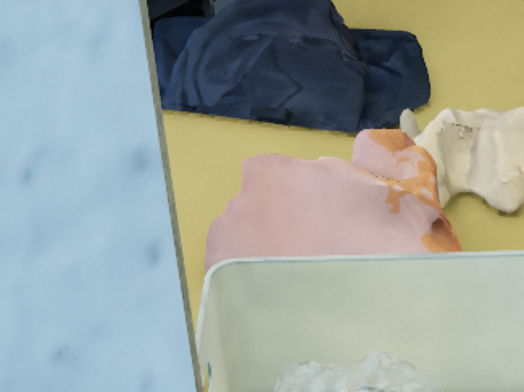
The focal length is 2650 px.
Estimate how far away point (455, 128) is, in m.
2.78
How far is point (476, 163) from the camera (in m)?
2.76
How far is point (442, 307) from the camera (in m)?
2.43
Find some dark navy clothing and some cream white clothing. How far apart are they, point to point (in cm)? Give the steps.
Dark navy clothing: pixel (334, 68), depth: about 289.3 cm
Cream white clothing: pixel (484, 144), depth: about 276.7 cm
Offset across the image: about 18.2 cm
Depth offset = 289.3 - 276.7 = 12.6 cm
Total distance = sqrt(offset across the image^2 + depth offset^2) = sqrt(18.2^2 + 12.6^2) = 22.1 cm
